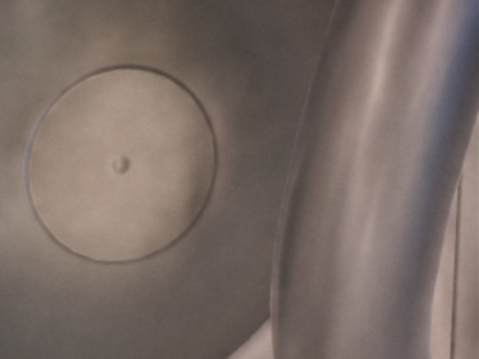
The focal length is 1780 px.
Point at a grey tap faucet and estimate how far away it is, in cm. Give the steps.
Pixel: (375, 228)
Opposite edges: (276, 230), (445, 239)
Size in the image = sqrt((445 - 276)^2 + (239 - 230)^2) = 169 px
Physical size: about 1.9 cm
Distance from the camera = focal length * physical size / size in the image = 1780 * 1.9 / 169 = 20.0 cm
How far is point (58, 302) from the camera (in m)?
0.436
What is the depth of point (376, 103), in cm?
19.3
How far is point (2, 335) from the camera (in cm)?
42.9
